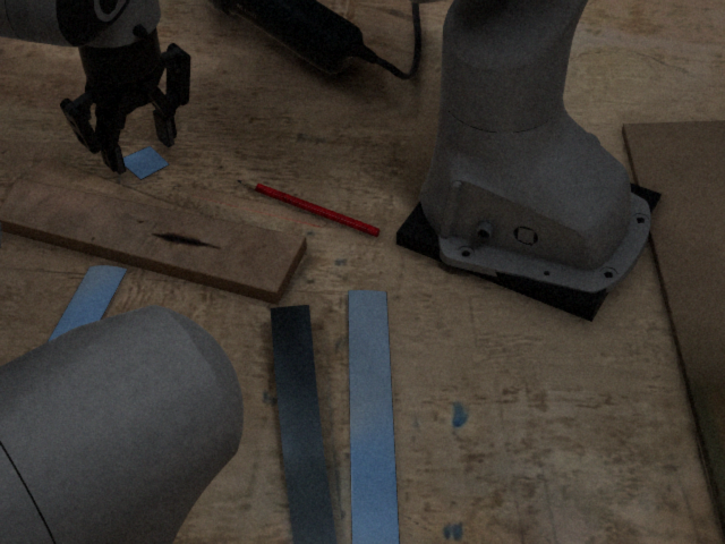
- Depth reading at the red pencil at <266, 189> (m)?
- About 1.27 meters
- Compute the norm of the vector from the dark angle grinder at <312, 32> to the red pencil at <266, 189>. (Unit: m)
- About 0.21 meters
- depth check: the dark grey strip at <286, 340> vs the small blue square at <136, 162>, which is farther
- The small blue square
